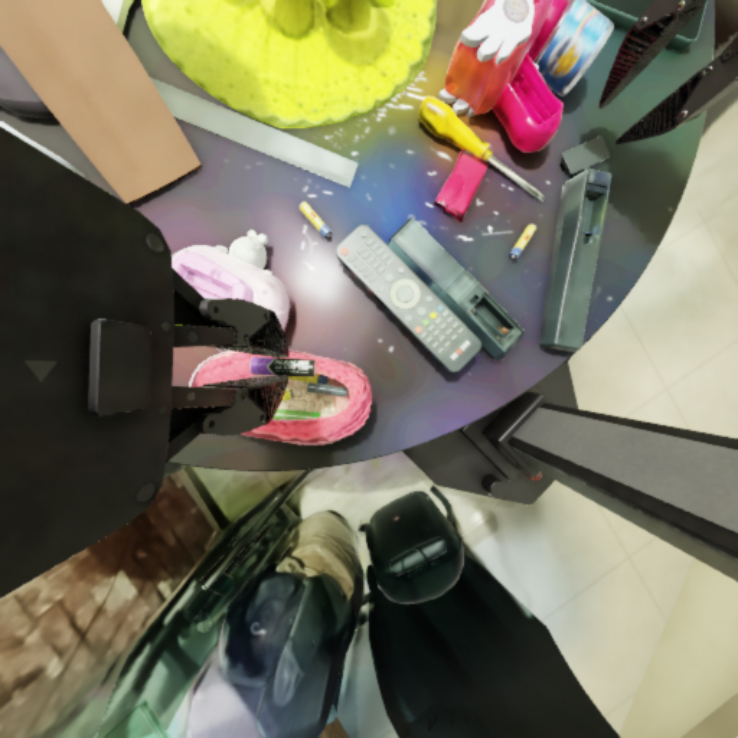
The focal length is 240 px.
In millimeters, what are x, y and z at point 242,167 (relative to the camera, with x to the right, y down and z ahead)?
(-141, -224, 265)

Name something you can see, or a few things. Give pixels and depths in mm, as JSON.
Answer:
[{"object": "brown rectangular slab", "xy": [97, 108], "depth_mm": 237}, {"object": "grey ruler", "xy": [270, 140], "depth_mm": 265}]

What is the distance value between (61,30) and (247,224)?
0.229 metres

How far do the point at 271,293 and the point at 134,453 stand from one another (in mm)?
207

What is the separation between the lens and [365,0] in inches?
10.64

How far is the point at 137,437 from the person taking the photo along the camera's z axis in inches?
2.41

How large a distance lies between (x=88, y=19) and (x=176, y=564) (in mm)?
1132

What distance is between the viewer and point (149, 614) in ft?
2.049

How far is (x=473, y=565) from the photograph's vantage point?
90.8cm

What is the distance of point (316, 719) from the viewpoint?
1.927ft

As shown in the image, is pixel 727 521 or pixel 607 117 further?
pixel 607 117

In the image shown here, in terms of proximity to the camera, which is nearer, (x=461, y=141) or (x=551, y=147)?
(x=461, y=141)

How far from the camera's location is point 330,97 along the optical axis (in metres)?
0.268

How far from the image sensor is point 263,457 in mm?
271

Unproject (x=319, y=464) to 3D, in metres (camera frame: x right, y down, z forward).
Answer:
(-0.058, 0.111, 0.275)

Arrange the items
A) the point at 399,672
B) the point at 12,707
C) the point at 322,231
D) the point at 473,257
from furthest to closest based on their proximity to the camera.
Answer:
the point at 399,672 > the point at 12,707 > the point at 473,257 > the point at 322,231

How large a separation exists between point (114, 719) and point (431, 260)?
803 mm

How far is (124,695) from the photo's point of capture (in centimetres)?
40.3
